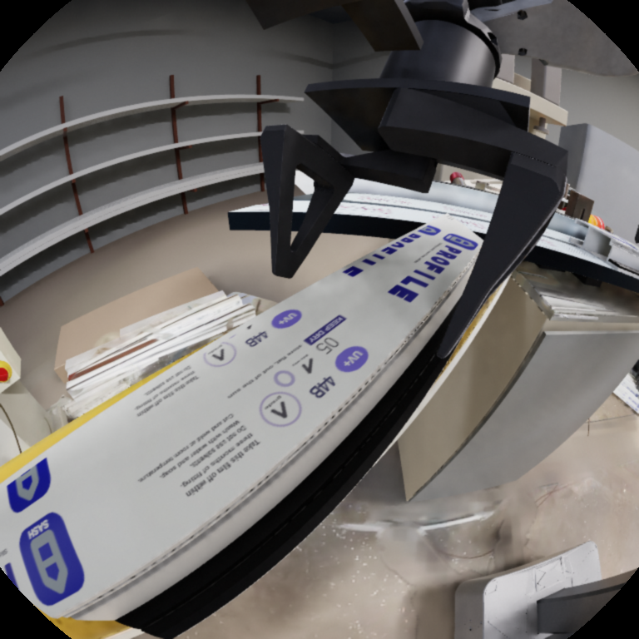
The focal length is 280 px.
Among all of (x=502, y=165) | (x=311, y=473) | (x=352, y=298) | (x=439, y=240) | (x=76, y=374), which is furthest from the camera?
(x=76, y=374)

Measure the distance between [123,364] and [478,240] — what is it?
1.524 meters

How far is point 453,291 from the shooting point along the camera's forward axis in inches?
6.42

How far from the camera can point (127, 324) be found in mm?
1401

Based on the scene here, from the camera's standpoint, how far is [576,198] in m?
0.345

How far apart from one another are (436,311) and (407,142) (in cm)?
9.0

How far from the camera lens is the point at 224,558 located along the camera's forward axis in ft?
0.223

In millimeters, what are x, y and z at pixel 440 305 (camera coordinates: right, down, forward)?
(69, -8, 149)

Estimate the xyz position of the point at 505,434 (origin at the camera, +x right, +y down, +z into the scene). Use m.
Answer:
(0.410, 0.254, 0.483)

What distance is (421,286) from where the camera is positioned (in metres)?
0.144

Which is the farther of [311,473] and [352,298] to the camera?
[352,298]

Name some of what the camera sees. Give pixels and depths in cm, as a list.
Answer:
- long film covered profile [354,196]: 37.7 cm

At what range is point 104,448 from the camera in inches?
2.58

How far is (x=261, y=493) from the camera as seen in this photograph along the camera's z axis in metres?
0.072

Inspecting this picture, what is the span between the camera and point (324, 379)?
9.4 cm

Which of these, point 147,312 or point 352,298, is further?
point 147,312

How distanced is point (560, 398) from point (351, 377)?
598 mm

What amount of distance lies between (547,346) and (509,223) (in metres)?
0.376
